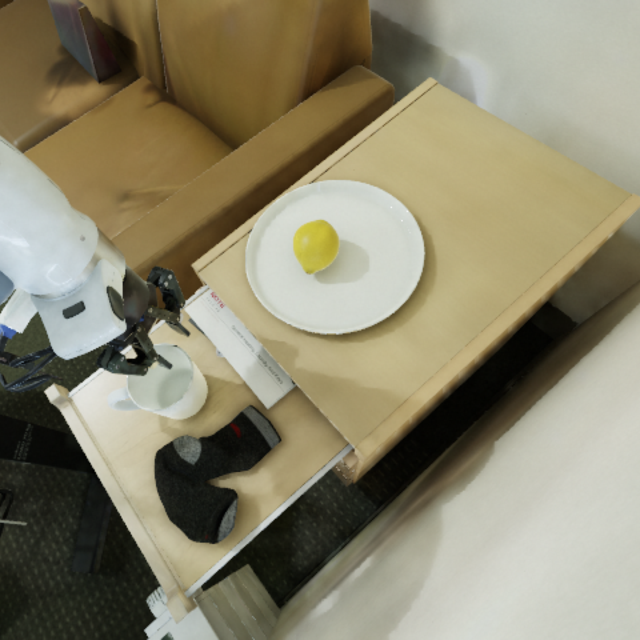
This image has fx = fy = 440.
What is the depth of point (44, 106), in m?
1.363
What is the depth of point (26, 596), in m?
1.221
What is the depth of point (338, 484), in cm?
120.3
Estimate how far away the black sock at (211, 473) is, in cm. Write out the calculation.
Actual span ≈ 18.8 cm
Opposite edges: (168, 517), (267, 418)
Span in the image = √((267 − 168)² + (517 − 418)²) = 140 px
Distance = focal length × actual span ÷ span in the image = 440 × 18.8 ÷ 140 = 59.1 cm
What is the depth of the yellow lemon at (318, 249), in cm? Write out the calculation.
Actual span ≈ 6.9 cm
Opposite edges: (305, 222), (327, 266)
Span in the image = √((327 − 305)² + (266 − 222)²) = 49 px
Distance = focal length × actual span ÷ span in the image = 440 × 6.9 ÷ 49 = 62.0 cm
